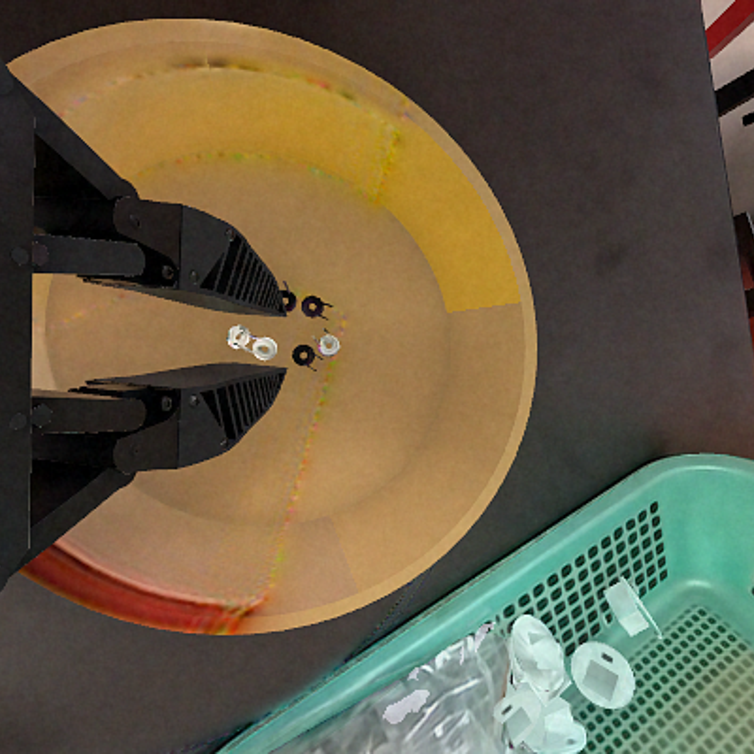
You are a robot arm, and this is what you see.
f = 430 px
Input: How far should the hand move laterally to line up with the white housing at (517, 717)? [inches]
Output: Right: 4.4 inches
Input: Determine the lateral and vertical displacement of the end effector required to align it with the surface at (589, 538) in the gripper's own frame. [inches]
Output: Right: 6.0 inches and down: 4.6 inches
Input: How much up-down offset separates the white housing at (517, 717) from the TCP's approach line in the tool frame? [inches]
Output: Down: 8.5 inches
Input: Moving forward 7 inches along where it's aimed, does the hand stay short of the surface at (589, 538)?
Output: No
Input: Suppose you drive the end effector forward by 4 inches. Would you still come up short of the white housing at (517, 717)?
Output: No
